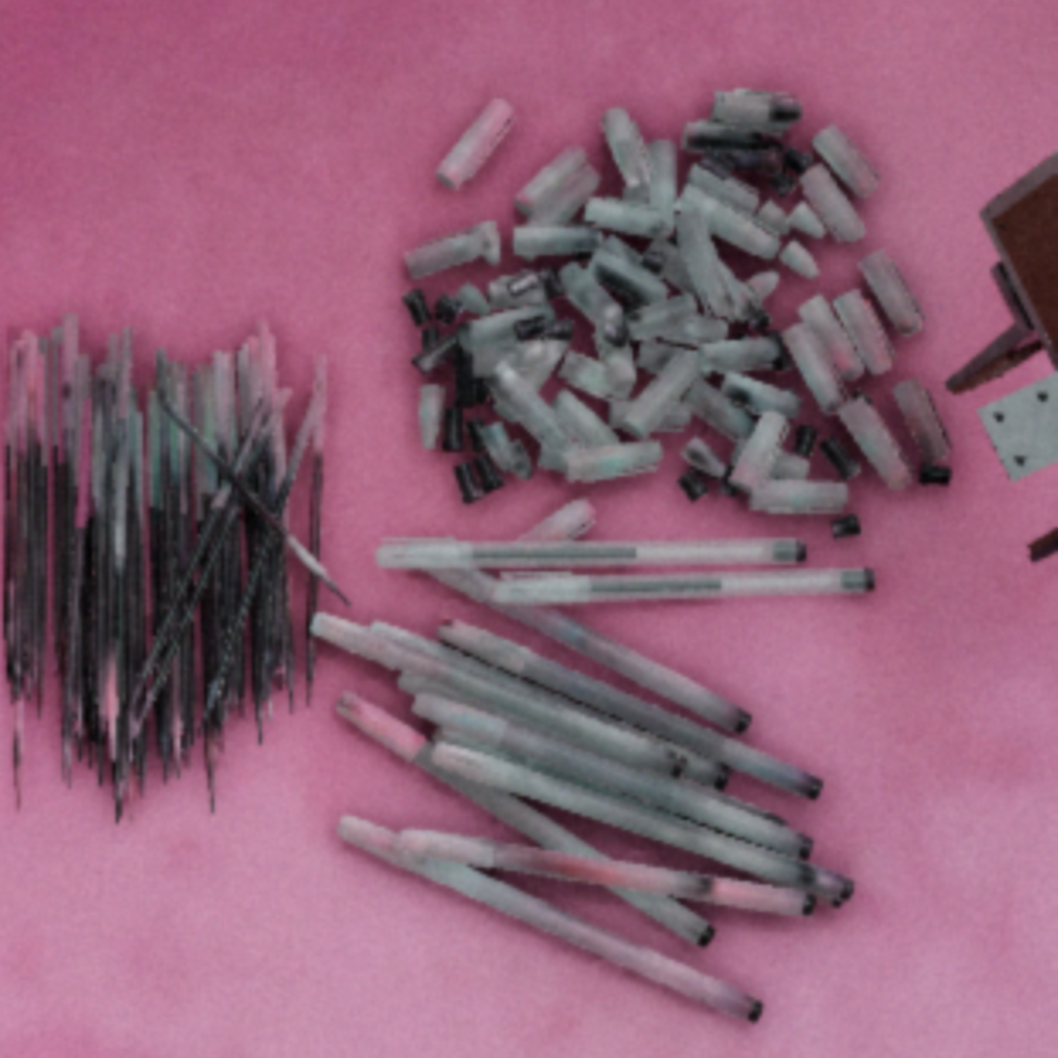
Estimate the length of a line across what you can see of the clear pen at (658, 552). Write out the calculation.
True span ≈ 12.1 cm
Edges: (473, 555), (795, 550)
Apparent span = √((795 − 473)² + (555 − 550)²) = 322 px
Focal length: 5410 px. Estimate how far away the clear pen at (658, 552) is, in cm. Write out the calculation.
Distance = focal length × true span / apparent span = 5410 × 12.1 / 322 = 203.3 cm
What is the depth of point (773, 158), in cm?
204.9
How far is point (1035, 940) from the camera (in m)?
2.00
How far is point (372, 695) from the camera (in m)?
2.03
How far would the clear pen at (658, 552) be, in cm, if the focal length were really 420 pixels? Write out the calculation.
Distance = focal length × true span / apparent span = 420 × 12.1 / 322 = 15.8 cm
